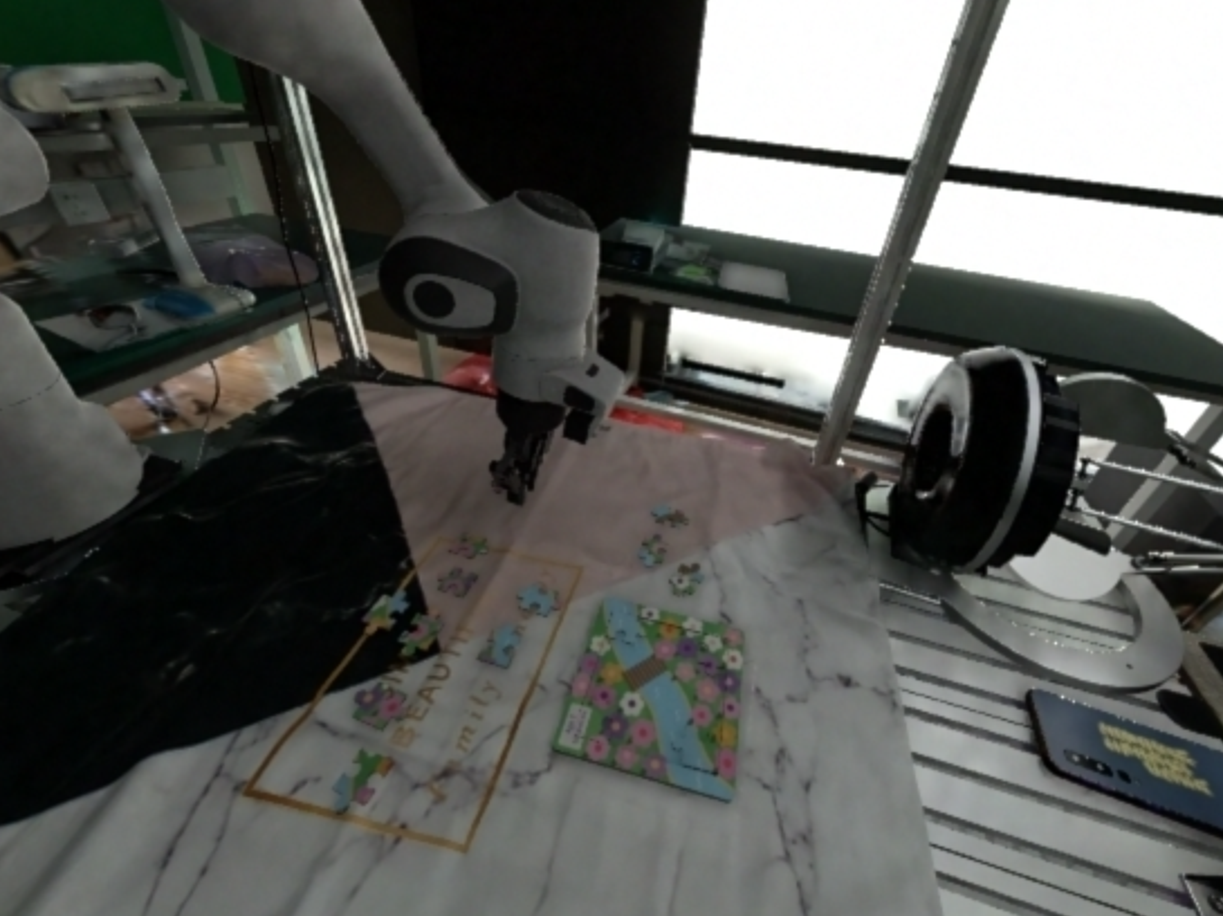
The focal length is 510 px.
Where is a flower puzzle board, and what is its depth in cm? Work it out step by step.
Position in the image: (678, 685)
Endpoints: (576, 671), (738, 717)
Apparent span = sqrt((738 - 576)^2 + (717 - 671)^2) = 168 px
True span ≈ 14.8 cm
Distance from the camera = focal length * true span / apparent span = 510 * 14.8 / 168 = 44.9 cm
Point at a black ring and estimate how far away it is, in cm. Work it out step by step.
Position in the image: (1015, 450)
Endpoints: (1035, 673), (1170, 431)
Apparent span = sqrt((1170 - 1035)^2 + (673 - 431)^2) = 277 px
True span ≈ 27.2 cm
Distance from the camera = focal length * true span / apparent span = 510 * 27.2 / 277 = 50.1 cm
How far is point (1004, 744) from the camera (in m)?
0.458
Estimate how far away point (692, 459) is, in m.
0.747
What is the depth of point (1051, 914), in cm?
36.1
